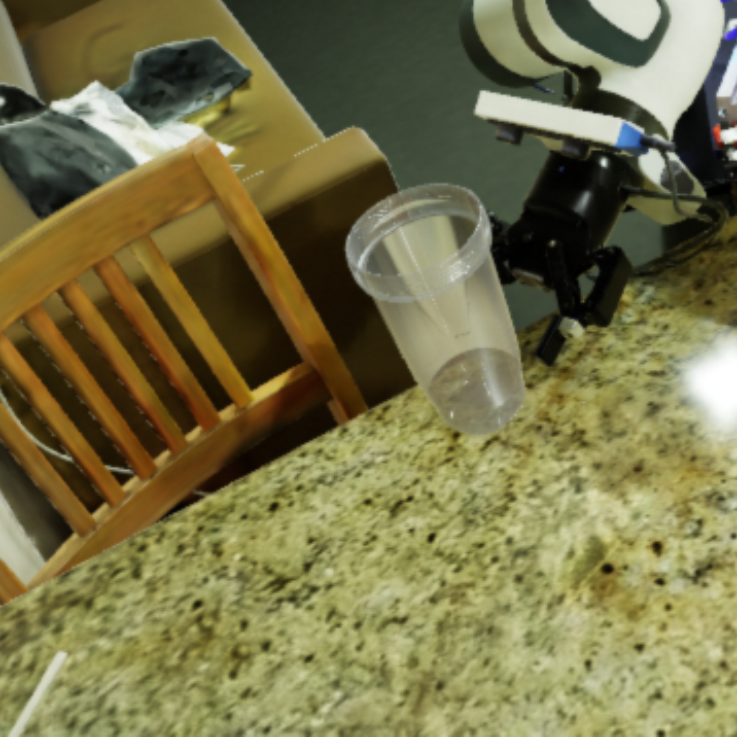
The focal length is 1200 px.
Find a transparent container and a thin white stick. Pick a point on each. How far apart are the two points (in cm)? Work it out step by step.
Transparent container: at (435, 318), depth ≈ 83.2 cm
Thin white stick: at (56, 663), depth ≈ 89.4 cm
Offset across the image ≈ 38.2 cm
Depth offset = 89.4 − 83.2 = 6.2 cm
Total distance = √(offset across the image² + depth offset²) = √(38.2² + 6.2²) = 38.7 cm
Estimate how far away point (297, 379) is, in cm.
143.1
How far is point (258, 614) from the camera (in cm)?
87.7
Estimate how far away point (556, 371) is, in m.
0.96
